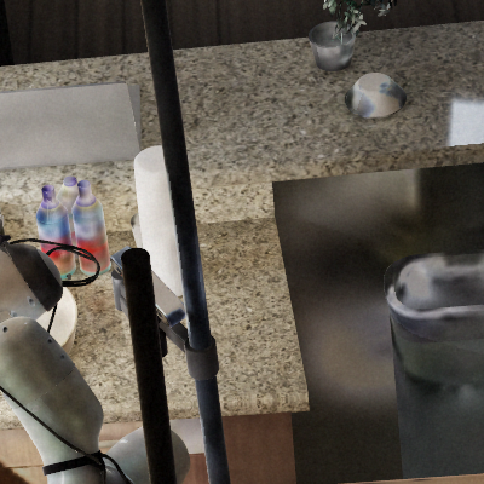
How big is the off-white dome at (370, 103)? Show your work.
Real size ≈ 9.1 cm
Endpoints: (358, 116), (393, 81)
Apparent size = √((393 - 358)² + (116 - 81)²) = 49 px
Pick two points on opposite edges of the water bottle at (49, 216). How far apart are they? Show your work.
Real size ≈ 5.6 cm
Endpoints: (36, 218), (67, 214)
Apparent size = √((67 - 36)² + (218 - 214)²) = 31 px
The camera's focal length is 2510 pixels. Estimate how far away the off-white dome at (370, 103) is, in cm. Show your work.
Depth = focal length · real size / apparent size = 2510 · 9.1 / 49 = 466.1 cm
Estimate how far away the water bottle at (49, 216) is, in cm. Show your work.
Depth = focal length · real size / apparent size = 2510 · 5.6 / 31 = 453.4 cm
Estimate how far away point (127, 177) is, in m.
4.552
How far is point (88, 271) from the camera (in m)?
4.526
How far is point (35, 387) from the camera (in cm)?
351.6
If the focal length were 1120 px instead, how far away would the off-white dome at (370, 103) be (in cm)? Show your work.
Depth = focal length · real size / apparent size = 1120 · 9.1 / 49 = 208.0 cm
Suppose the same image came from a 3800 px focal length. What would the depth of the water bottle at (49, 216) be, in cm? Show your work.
Depth = focal length · real size / apparent size = 3800 · 5.6 / 31 = 686.5 cm
